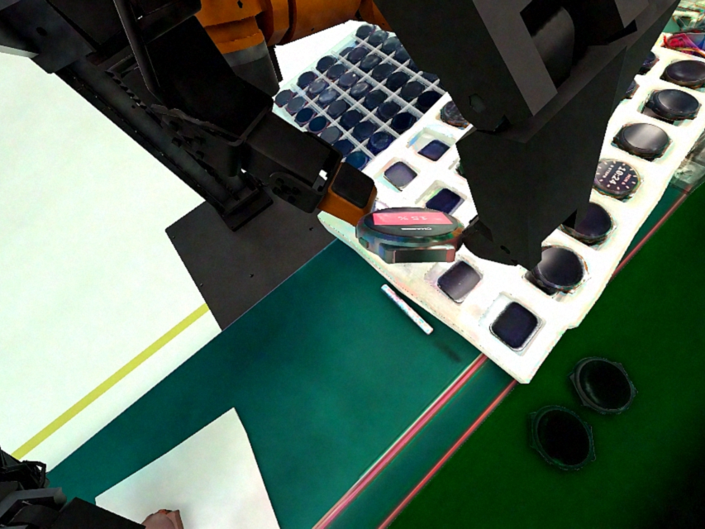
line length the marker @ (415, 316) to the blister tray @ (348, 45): 80.0 cm
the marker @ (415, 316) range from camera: 31.2 cm
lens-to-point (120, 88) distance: 58.3 cm
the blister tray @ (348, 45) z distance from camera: 73.0 cm
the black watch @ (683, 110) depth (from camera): 29.4 cm
